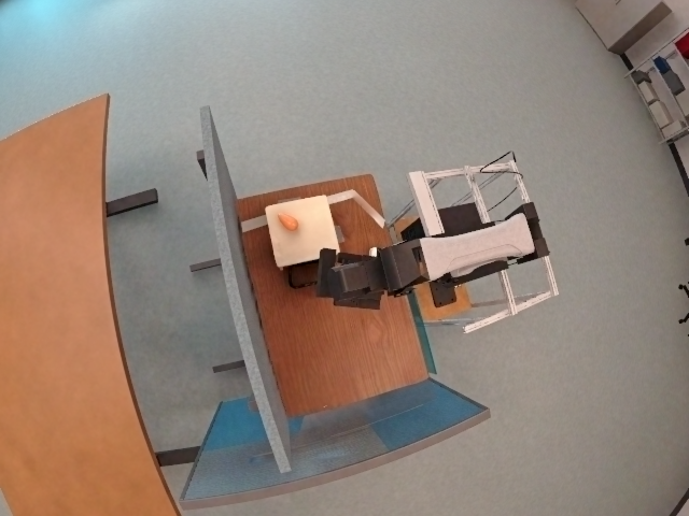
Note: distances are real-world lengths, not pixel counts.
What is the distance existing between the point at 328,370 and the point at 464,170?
74.4 cm

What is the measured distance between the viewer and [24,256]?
0.686 meters

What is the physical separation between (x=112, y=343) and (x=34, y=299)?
12.66 inches

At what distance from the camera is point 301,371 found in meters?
0.800

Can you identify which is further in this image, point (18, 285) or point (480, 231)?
point (18, 285)

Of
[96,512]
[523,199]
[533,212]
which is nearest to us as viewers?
[533,212]

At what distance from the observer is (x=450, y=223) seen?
4.072 feet

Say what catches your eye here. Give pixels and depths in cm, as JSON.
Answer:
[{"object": "cream drawer cabinet", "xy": [300, 241], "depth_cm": 76.2}]

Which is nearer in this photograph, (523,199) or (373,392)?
(373,392)

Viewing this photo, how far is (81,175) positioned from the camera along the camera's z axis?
771 millimetres

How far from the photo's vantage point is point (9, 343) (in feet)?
2.040

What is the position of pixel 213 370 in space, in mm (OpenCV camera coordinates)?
(-602, 518, 1387)

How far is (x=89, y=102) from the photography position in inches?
32.15

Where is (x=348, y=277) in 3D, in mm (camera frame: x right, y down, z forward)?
(6, 31, 519)

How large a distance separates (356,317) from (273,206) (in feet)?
1.153

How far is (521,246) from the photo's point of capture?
46.5 centimetres

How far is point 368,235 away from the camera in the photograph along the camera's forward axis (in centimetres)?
90.4

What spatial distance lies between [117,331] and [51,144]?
0.698m
